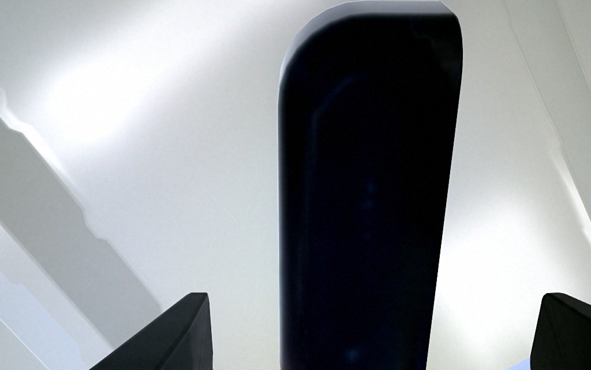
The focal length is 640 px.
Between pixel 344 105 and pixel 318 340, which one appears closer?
pixel 344 105

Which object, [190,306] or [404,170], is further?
[404,170]

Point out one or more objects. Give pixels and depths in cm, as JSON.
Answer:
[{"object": "dark case", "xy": [358, 145], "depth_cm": 10.7}]

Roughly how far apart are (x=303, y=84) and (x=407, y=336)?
0.054 m

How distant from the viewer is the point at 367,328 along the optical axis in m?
0.124

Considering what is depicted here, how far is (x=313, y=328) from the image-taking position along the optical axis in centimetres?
12.4

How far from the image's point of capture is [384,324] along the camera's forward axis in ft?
0.406

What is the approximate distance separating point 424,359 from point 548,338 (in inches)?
1.49

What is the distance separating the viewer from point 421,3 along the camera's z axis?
0.370 ft

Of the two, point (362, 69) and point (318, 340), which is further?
point (318, 340)

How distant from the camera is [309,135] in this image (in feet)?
0.351

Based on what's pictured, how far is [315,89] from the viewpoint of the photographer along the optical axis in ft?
0.340

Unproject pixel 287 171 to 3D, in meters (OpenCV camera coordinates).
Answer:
(-0.001, -0.002, 0.113)

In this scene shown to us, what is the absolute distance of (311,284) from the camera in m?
0.120

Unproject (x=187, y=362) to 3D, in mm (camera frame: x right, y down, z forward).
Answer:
(-13, 22, 77)

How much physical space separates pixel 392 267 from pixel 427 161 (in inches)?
0.87

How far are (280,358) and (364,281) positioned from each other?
0.029 meters

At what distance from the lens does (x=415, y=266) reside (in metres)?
0.118
